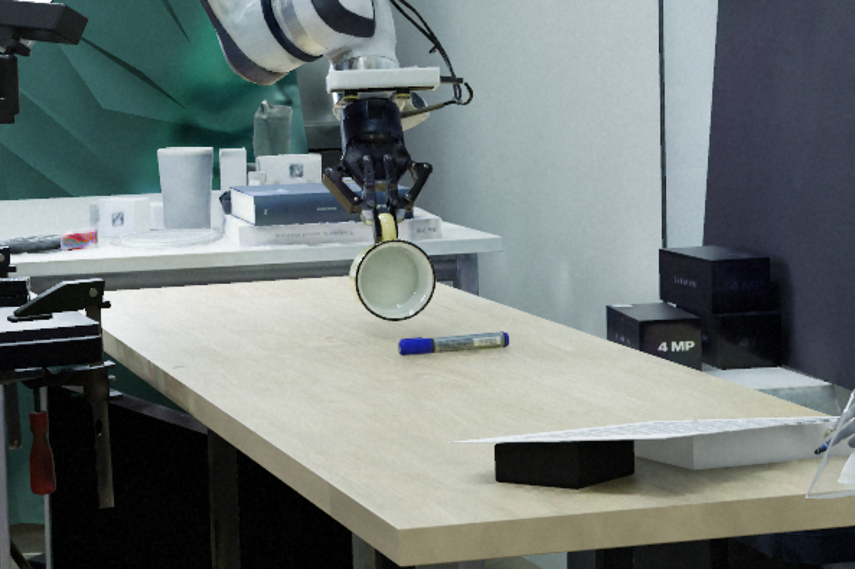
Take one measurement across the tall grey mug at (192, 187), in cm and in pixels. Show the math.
Actual size ≈ 7.7 cm
Edge pixels: (161, 187), (211, 187)
Apparent size = 211 - 161 = 50 px
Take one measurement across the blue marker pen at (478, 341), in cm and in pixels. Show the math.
Actual size ≈ 9.1 cm
Edge pixels: (431, 345), (508, 339)
Apparent size = sqrt((508 - 431)^2 + (345 - 339)^2) = 77 px
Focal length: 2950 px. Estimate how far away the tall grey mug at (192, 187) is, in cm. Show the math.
Depth = focal length * actual size / apparent size = 2950 * 7.7 / 50 = 454.3 cm
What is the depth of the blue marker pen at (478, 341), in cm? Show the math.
Depth = focal length * actual size / apparent size = 2950 * 9.1 / 77 = 348.6 cm
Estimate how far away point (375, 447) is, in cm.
266.8
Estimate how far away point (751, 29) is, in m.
4.280
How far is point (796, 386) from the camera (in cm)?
391.8
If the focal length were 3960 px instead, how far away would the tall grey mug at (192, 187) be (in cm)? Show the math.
Depth = focal length * actual size / apparent size = 3960 * 7.7 / 50 = 609.8 cm
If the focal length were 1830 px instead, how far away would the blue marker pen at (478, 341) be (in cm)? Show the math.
Depth = focal length * actual size / apparent size = 1830 * 9.1 / 77 = 216.3 cm
